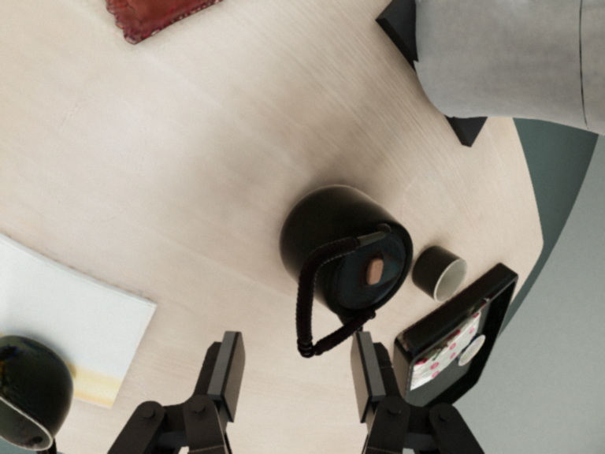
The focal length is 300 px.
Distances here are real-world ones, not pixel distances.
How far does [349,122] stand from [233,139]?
0.305 feet

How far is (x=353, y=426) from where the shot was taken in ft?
1.53

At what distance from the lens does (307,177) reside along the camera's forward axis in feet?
0.76

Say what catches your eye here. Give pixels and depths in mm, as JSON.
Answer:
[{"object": "black teapot", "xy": [330, 225], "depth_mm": 195}, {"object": "dark cup", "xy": [440, 272], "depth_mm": 298}]

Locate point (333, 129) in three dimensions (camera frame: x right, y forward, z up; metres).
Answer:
(0.024, 0.225, 0.075)

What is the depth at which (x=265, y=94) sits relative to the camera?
19.3cm

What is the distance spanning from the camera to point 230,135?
0.636ft

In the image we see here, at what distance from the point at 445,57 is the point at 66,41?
269mm

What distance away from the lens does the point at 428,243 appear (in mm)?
334

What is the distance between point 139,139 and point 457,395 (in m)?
0.78

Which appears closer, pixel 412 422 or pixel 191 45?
pixel 412 422

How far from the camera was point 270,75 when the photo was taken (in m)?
0.19

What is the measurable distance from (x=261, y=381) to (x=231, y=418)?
8.73 inches

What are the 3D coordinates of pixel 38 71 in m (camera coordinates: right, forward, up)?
(-0.163, 0.118, 0.096)

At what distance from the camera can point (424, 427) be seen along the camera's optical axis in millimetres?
85

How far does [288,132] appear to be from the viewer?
0.693 ft

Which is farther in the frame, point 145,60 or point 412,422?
point 145,60

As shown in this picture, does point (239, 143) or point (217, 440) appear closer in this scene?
point (217, 440)
